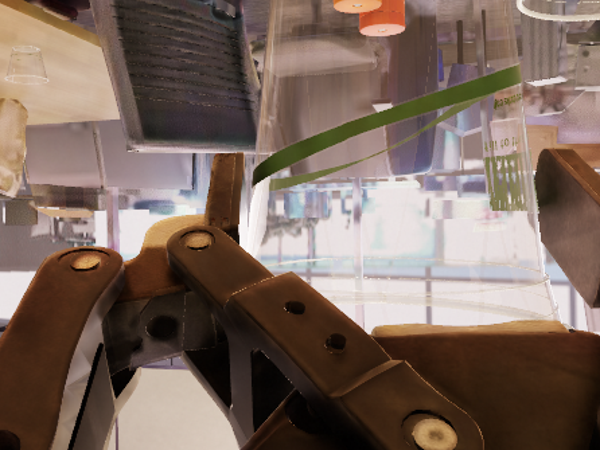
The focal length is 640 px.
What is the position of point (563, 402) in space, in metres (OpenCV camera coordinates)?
(0.035, 0.024, 0.085)

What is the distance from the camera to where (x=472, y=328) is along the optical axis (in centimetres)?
9.7

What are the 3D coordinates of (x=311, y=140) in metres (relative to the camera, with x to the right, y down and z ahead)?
(0.002, -0.018, 0.132)

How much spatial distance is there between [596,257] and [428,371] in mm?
62

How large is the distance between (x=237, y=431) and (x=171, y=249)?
33 mm

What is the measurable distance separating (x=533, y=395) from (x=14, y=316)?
0.075 meters

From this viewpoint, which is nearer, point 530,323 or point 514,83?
point 530,323

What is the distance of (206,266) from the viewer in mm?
106

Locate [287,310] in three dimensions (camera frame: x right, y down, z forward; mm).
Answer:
(-2, 12, 92)

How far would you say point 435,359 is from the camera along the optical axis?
92 millimetres

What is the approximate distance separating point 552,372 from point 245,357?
0.044 m

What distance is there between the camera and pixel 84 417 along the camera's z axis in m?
0.089

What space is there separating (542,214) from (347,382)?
95 mm

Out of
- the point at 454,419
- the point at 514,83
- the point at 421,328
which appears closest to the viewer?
the point at 454,419

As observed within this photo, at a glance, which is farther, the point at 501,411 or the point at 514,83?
the point at 514,83

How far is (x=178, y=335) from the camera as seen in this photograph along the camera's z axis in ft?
0.371

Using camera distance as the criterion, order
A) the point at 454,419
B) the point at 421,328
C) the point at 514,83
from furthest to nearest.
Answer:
1. the point at 514,83
2. the point at 421,328
3. the point at 454,419

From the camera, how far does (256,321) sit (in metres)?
0.089

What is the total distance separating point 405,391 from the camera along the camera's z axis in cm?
7.7

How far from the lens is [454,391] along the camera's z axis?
87 mm

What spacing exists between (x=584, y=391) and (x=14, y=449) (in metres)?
0.074

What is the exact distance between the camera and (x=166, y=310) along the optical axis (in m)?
0.109
